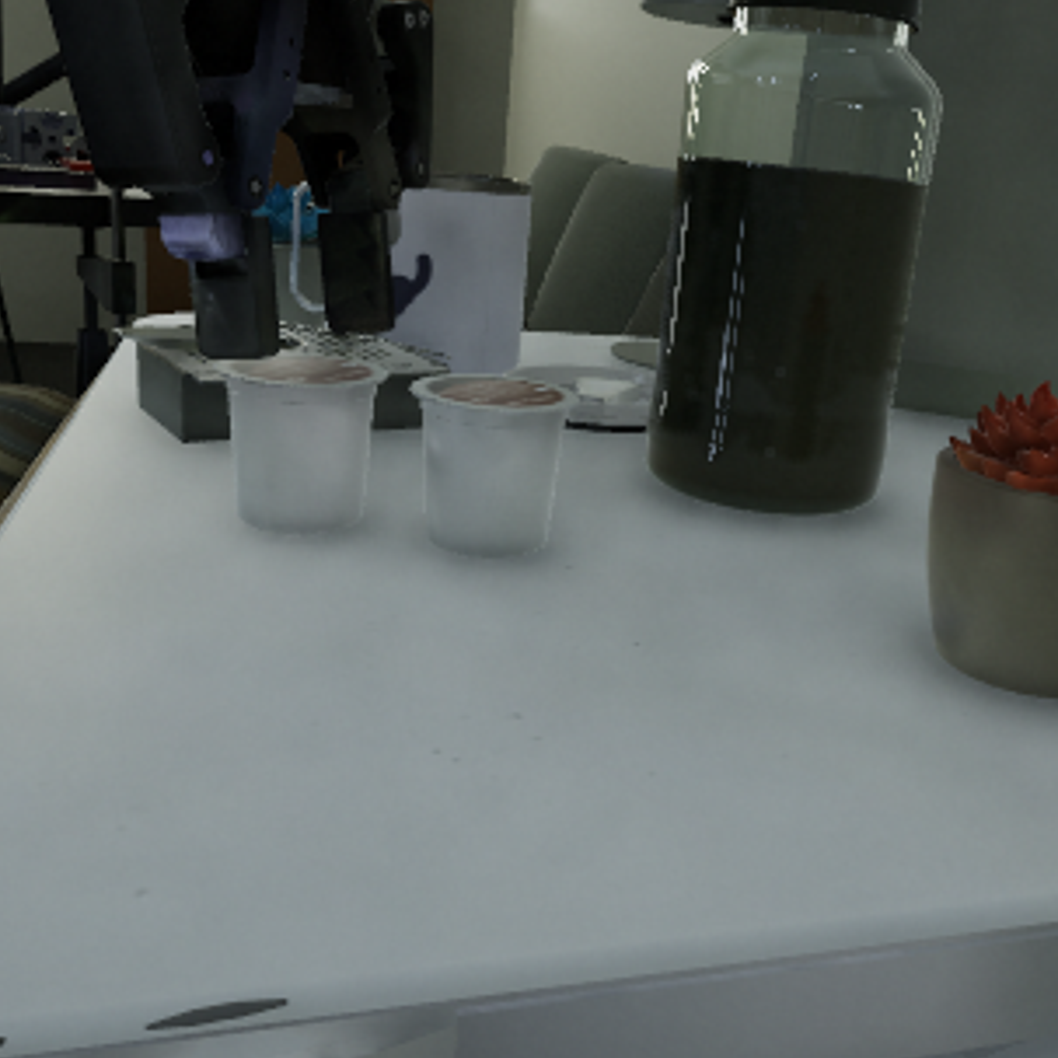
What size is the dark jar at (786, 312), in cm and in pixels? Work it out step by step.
Physical size ≈ 16.7 cm
Edges: (761, 513), (824, 10)
Size in the image = √((824 − 761)² + (513 − 10)²) = 507 px
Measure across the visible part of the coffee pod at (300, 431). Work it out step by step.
Physical size ≈ 5.6 cm
Edges: (300, 352), (300, 533)
Size in the image = 533 − 352 = 181 px
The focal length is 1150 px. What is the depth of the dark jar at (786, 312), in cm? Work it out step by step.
Depth = focal length × physical size ÷ size in the image = 1150 × 16.7 ÷ 507 = 37.9 cm
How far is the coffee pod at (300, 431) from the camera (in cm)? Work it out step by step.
Depth = focal length × physical size ÷ size in the image = 1150 × 5.6 ÷ 181 = 35.6 cm
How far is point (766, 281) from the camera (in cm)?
38.4
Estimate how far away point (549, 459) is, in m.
0.34
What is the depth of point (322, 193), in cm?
35.8
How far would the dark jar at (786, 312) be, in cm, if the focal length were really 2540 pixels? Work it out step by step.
Depth = focal length × physical size ÷ size in the image = 2540 × 16.7 ÷ 507 = 83.7 cm
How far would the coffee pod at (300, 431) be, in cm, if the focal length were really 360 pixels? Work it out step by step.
Depth = focal length × physical size ÷ size in the image = 360 × 5.6 ÷ 181 = 11.1 cm
